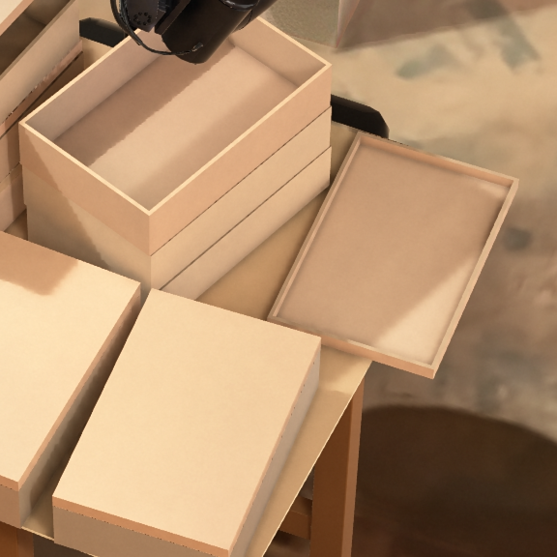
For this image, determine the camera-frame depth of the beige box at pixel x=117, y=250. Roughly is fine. 4.5 metres.
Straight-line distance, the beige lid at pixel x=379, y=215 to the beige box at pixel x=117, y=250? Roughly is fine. 0.4 metres.
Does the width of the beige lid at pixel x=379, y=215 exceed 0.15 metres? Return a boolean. True
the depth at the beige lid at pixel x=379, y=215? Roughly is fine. 4.7 metres.
